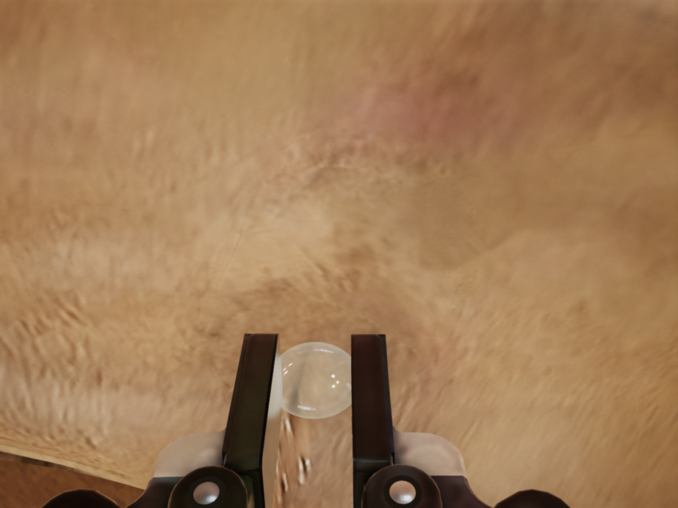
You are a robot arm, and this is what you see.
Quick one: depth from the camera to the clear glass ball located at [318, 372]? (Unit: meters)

0.14m.

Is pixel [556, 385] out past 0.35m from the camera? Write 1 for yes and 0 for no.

0

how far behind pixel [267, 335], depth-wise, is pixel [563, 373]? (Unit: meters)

0.05m.

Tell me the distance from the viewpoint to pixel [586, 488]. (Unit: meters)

0.20m.

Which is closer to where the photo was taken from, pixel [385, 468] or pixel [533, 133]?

Pixel [385, 468].

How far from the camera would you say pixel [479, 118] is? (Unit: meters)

0.16m.

